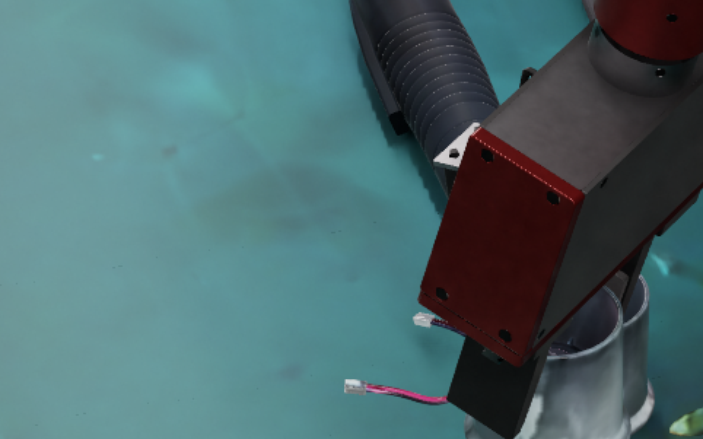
how far away is the black electric screwdriver at pixel (x=419, y=89) from the camera in this shot
[cm] No need to be exact. Say it as you would aloud.
two hundred thirty-four centimetres

How far is the spot at (x=430, y=229) from me, looking through this camera, in cm? No need to be exact. Say it as you would aloud.
two hundred thirty-two centimetres

Okay, the spot at (x=188, y=131) versus the spot at (x=428, y=277): which one's closer to the camera?
the spot at (x=428, y=277)

I need to know which is nearer the camera, the spot at (x=146, y=384) or the spot at (x=498, y=288).
the spot at (x=498, y=288)

How far is the spot at (x=639, y=105) from me, looking through this camera, in cm? No need to be exact. Say it as you would aloud.
one hundred ninety-three centimetres

What depth would a depth sensor at the camera report for the spot at (x=622, y=258), in cm? No need to be exact. Say it as you would aloud.
one hundred ninety-nine centimetres

Distance from the spot at (x=639, y=105) to the black electric screwdriver at pixel (x=419, y=89), in cm? No need to be exact. Say it as you would aloud.
forty-two centimetres

